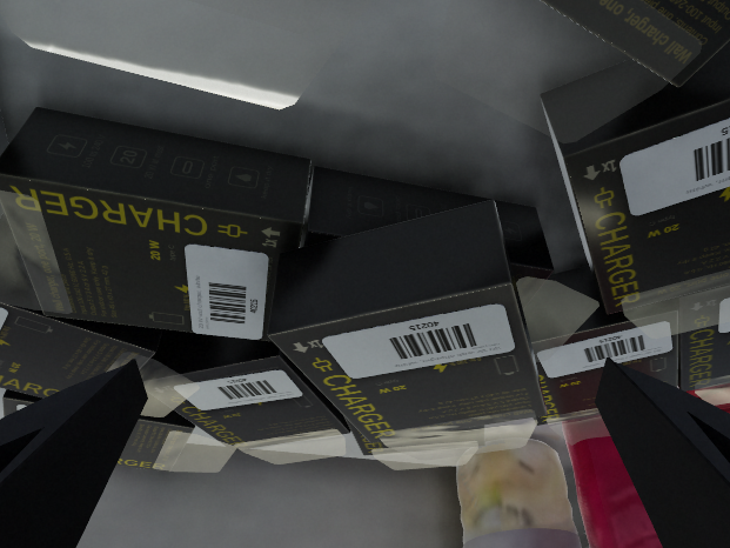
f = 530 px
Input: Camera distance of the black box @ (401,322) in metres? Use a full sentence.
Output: In camera coordinates, the black box @ (401,322) has a depth of 0.156 meters.
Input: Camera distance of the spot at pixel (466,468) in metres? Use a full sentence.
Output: In camera coordinates, the spot at pixel (466,468) has a depth of 0.391 meters.
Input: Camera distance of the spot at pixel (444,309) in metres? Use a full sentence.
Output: In camera coordinates, the spot at pixel (444,309) has a depth of 0.151 meters.
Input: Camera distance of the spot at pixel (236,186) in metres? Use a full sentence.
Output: In camera coordinates, the spot at pixel (236,186) has a depth of 0.175 meters.
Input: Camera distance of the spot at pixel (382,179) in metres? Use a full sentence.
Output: In camera coordinates, the spot at pixel (382,179) has a depth of 0.198 meters.
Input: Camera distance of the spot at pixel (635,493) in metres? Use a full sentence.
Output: In camera coordinates, the spot at pixel (635,493) has a depth of 0.276 meters.
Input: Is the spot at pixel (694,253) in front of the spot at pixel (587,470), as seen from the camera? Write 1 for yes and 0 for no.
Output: 1
